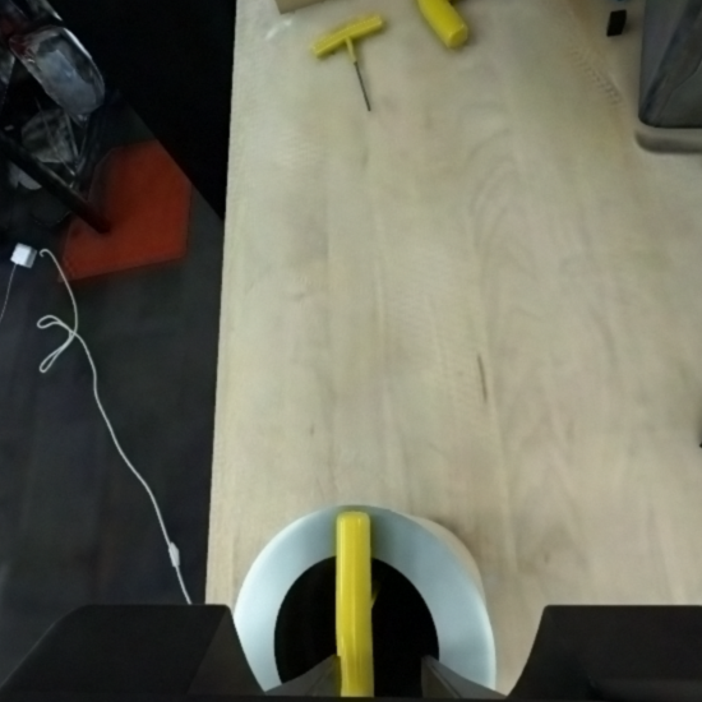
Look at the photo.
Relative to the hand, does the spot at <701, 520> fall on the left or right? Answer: right
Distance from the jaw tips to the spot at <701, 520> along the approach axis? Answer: 0.132 m
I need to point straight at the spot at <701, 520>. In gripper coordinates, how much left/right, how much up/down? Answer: right: 0.203 m and down: 0.027 m
